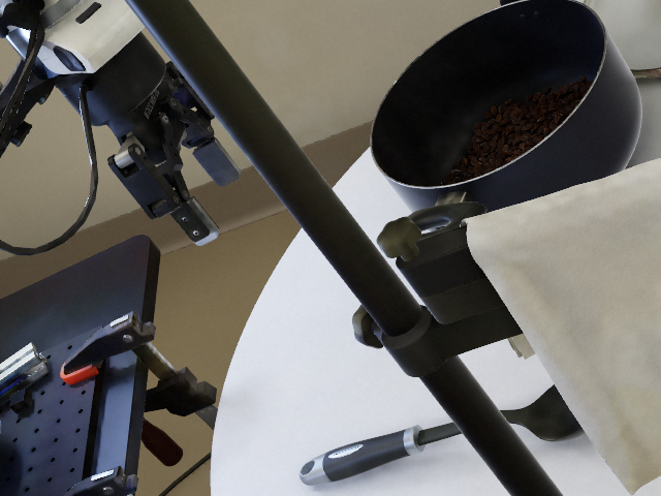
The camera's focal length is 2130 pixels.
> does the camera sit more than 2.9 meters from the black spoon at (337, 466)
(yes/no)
no
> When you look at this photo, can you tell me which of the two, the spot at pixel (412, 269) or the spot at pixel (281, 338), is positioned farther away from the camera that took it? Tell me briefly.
Looks like the spot at pixel (281, 338).
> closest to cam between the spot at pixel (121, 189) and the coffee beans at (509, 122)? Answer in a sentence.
The coffee beans at (509, 122) are closer.
